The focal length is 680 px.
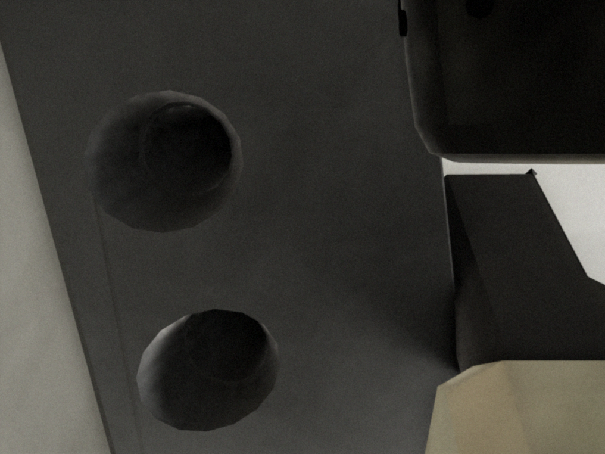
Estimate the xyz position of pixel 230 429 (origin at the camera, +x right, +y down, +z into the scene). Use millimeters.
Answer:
(-9, 26, 86)

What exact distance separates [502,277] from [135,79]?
5.2 centimetres

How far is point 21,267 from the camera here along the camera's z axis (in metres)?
0.110

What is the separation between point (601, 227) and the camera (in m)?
0.136

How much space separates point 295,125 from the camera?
8.0 cm

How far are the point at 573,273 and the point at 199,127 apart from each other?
56 millimetres

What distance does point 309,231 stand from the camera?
0.083 m

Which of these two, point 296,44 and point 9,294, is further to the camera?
point 9,294

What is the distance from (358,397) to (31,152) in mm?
51

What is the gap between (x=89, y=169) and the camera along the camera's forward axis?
7.5cm

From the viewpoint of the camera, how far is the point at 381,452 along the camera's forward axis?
0.308ft

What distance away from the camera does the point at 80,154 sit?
7.3 centimetres

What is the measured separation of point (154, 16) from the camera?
7.3cm

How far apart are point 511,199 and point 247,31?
0.051m

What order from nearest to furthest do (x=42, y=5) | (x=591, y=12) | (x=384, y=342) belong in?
(x=591, y=12)
(x=42, y=5)
(x=384, y=342)

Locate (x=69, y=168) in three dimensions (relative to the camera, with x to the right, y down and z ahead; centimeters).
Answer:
(-2.5, -0.6, 7.3)

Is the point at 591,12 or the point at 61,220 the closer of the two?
the point at 591,12

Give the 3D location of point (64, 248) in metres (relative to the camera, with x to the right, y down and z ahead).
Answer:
(-0.026, 0.002, 0.075)

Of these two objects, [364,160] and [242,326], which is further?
[242,326]

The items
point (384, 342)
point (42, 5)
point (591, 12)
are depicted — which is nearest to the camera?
point (591, 12)

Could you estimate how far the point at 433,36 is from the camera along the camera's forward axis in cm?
2.5

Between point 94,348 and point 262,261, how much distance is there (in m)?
0.022

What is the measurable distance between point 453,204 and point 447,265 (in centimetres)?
1.7
